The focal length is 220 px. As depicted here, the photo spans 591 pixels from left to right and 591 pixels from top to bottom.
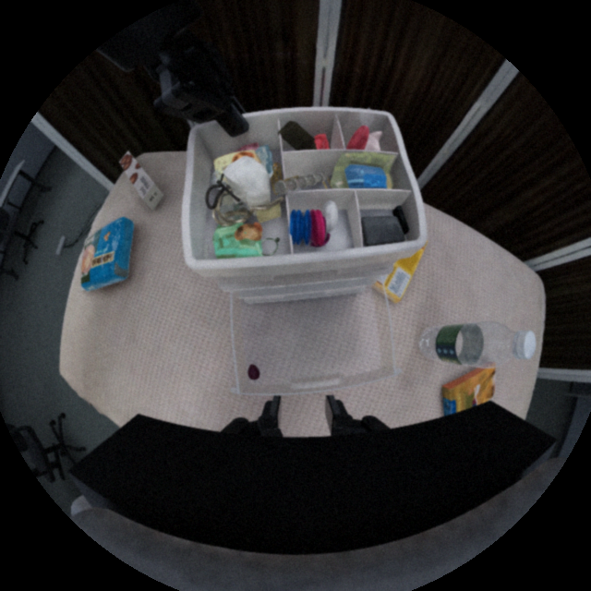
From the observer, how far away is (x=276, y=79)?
0.458m

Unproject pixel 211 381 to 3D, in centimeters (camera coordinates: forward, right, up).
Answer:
(35.3, -15.2, -15.5)

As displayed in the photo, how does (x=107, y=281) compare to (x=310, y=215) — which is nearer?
(x=310, y=215)

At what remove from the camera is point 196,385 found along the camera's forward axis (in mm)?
352

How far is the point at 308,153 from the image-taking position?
170mm

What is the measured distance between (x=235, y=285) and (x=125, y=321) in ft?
1.102

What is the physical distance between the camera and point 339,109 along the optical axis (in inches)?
6.23

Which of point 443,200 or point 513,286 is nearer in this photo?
point 513,286

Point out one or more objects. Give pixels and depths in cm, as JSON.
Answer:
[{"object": "clear water bottle", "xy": [489, 344], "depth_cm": 17.7}, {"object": "blue snack bag", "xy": [110, 264], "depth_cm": 34.1}, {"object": "long white box", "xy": [137, 180], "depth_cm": 37.9}]

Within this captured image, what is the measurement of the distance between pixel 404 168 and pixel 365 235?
0.262 ft

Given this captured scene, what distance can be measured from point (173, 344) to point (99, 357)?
0.245 m

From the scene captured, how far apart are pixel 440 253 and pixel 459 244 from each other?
0.070m

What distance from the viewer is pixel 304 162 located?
182 millimetres

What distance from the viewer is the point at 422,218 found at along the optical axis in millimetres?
161

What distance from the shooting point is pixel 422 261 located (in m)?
0.382

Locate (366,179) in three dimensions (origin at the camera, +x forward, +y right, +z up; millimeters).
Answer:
(169, 63, 103)

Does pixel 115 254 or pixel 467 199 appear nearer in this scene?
pixel 115 254

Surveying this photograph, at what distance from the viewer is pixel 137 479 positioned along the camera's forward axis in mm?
19
